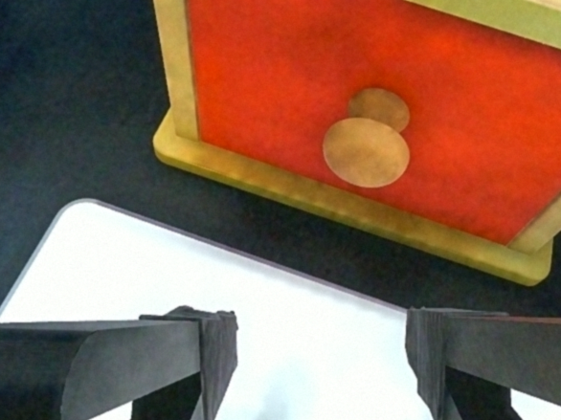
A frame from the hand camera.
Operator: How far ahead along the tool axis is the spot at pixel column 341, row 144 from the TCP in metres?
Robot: 0.02 m
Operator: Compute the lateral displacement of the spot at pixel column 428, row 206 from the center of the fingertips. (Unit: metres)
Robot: 0.04 m right
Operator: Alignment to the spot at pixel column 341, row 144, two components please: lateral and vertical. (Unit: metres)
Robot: 0.01 m right, 0.04 m up
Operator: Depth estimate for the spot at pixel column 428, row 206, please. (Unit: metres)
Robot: 0.19 m
